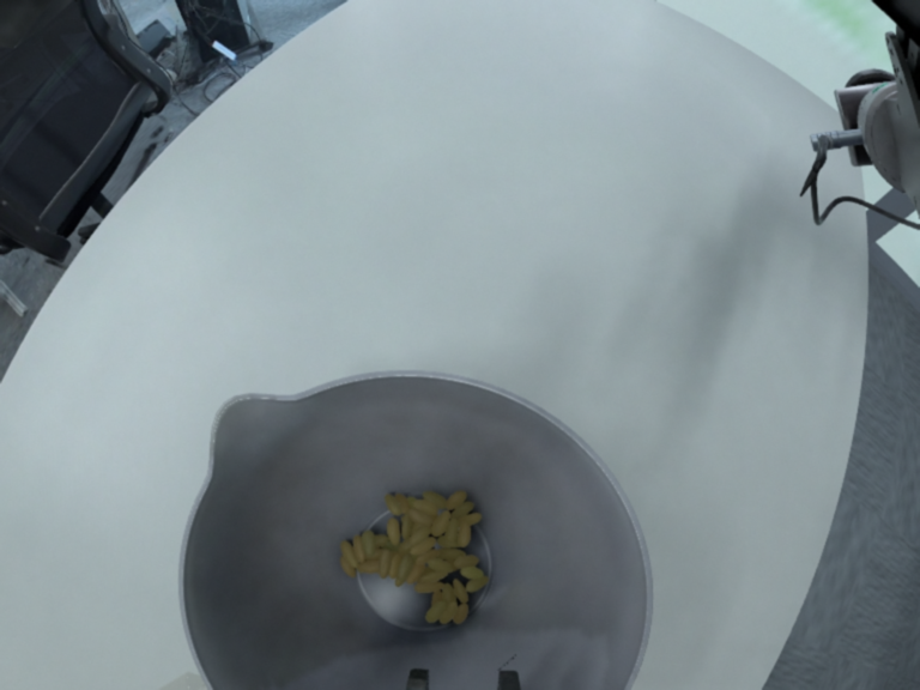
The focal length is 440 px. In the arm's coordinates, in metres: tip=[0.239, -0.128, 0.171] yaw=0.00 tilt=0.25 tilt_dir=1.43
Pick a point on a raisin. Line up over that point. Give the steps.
Raisin: at (436, 612)
Going straight down, the gripper lands at: (456, 618)
Error right in the image ≈ -0.013 m
Error up in the image ≈ 0.005 m
Image right, in the arm's axes = (cos(yaw), sin(yaw)) = (cos(0.00), sin(0.00)) = (1.000, 0.000)
Image up, in the arm's axes = (-sin(yaw), cos(yaw)) = (0.000, 1.000)
Move = error right · image right + error up · image up = -0.013 · (1.000, 0.000) + 0.005 · (0.000, 1.000) = (-0.013, 0.005) m
Goal = tip + move = (0.239, -0.128) + (-0.013, 0.005) = (0.226, -0.123) m
Distance to move = √((-0.013)² + 0.005²) = 0.014 m
Lined up before the move (within 0.02 m)? 0.014 < 0.02, so yes
